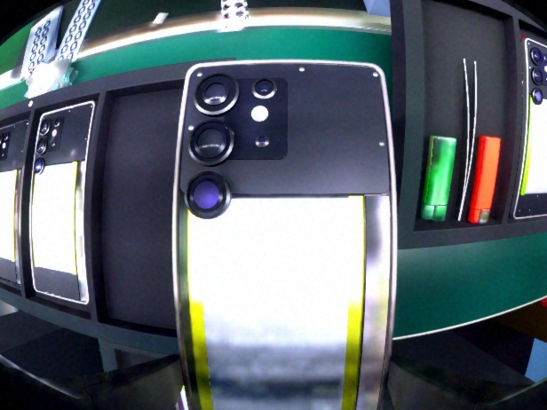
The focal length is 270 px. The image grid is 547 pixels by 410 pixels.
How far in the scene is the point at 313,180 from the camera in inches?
3.47

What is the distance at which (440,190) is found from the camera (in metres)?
0.171

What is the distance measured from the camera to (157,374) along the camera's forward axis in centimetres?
7.0

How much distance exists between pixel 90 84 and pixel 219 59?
11.7 cm

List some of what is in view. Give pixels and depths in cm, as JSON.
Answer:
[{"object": "phone", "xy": [243, 192], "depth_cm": 8.9}, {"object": "long ring-patterned strip", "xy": [65, 51], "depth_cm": 23.6}, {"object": "green lighter", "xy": [438, 190], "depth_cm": 17.1}]

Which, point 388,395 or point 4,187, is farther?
point 388,395

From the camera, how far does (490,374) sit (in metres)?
0.209

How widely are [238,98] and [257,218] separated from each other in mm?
42

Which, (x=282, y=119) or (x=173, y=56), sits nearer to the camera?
(x=282, y=119)

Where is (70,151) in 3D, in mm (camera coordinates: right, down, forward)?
(-170, -41, 179)

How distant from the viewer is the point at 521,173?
0.534 ft

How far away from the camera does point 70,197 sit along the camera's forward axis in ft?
0.579

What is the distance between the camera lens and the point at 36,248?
0.579ft

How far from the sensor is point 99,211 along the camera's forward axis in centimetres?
17.8

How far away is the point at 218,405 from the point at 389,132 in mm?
121

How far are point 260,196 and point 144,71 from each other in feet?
0.522

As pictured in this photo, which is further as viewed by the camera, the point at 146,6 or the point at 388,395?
the point at 388,395

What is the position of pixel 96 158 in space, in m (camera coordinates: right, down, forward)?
(-0.134, -0.032, 0.172)
